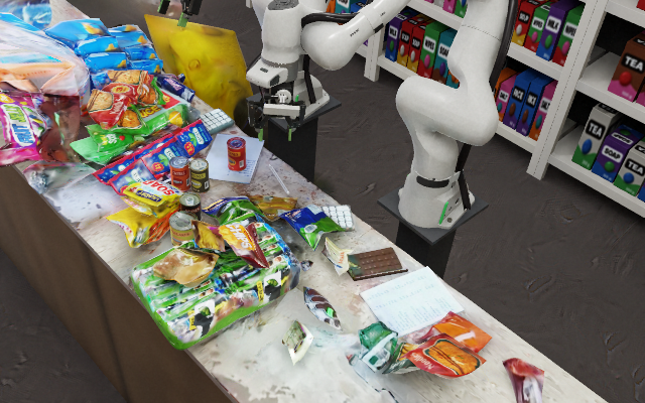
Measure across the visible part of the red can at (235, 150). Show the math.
True size ≈ 10.1 cm
Edge pixels: (235, 137), (237, 172)
Apparent size = √((237 − 235)² + (172 − 137)²) = 35 px
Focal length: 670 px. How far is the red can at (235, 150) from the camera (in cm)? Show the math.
Distance from the camera = focal length × true size / apparent size = 670 × 10.1 / 35 = 193.3 cm
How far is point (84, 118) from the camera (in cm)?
199.8
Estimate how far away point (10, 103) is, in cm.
185.6
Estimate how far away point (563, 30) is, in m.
3.09
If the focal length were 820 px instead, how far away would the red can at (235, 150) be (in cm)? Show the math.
Distance from the camera = focal length × true size / apparent size = 820 × 10.1 / 35 = 236.6 cm
